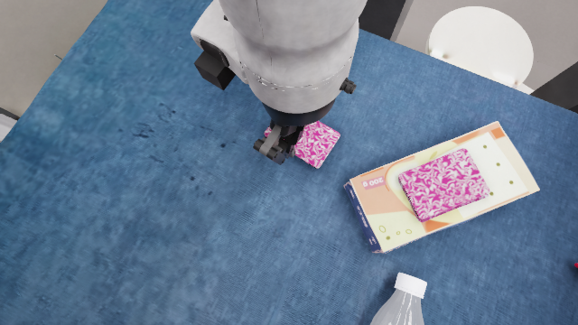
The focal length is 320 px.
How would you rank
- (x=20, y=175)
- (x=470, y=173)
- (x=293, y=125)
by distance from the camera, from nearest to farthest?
1. (x=293, y=125)
2. (x=470, y=173)
3. (x=20, y=175)

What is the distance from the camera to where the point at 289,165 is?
0.450 m

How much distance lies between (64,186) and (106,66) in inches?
7.58

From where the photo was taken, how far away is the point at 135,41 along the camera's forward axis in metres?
0.513

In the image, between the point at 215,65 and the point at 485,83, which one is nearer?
the point at 215,65

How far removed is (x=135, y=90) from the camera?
491 mm

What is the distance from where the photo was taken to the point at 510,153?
15.24 inches

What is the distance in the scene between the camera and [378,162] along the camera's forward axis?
445 millimetres

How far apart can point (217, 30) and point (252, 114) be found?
0.222 metres

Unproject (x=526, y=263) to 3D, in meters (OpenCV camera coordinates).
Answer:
(0.297, 0.126, 0.403)

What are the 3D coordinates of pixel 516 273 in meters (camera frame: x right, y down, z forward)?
(0.282, 0.138, 0.401)

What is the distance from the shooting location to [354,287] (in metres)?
0.406

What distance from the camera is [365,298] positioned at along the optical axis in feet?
1.319

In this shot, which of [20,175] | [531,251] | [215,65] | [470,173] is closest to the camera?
[215,65]

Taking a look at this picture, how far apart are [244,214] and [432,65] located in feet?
1.141

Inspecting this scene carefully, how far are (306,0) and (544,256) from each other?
0.448 metres

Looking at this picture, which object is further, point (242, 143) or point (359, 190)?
point (242, 143)

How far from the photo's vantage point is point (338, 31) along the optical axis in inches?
6.78

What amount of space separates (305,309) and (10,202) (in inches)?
17.18

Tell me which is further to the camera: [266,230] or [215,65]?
[266,230]

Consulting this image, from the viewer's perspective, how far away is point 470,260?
0.407 meters

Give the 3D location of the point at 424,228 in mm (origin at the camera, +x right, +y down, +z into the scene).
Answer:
(156, 76, 371)

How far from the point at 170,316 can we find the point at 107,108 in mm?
311
